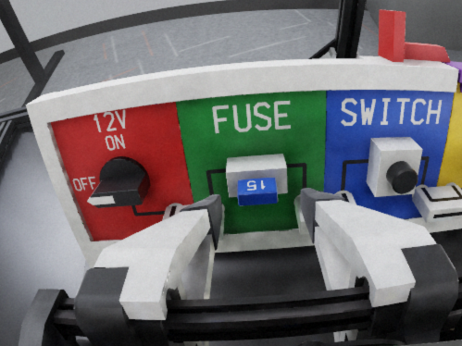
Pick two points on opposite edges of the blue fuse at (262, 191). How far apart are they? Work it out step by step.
True size ≈ 2.0 cm
Endpoints: (237, 193), (277, 190)
Size in pixels = √((277 - 237)² + (193 - 190)²) = 40 px
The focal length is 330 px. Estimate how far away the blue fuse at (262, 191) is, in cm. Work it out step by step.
Depth = focal length × true size / size in pixels = 330 × 2.0 / 40 = 16.5 cm
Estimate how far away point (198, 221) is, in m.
0.121
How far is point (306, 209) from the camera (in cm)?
15.2
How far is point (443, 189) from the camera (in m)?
0.197
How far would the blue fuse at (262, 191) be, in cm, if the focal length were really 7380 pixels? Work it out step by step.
Depth = focal length × true size / size in pixels = 7380 × 2.0 / 40 = 369.0 cm
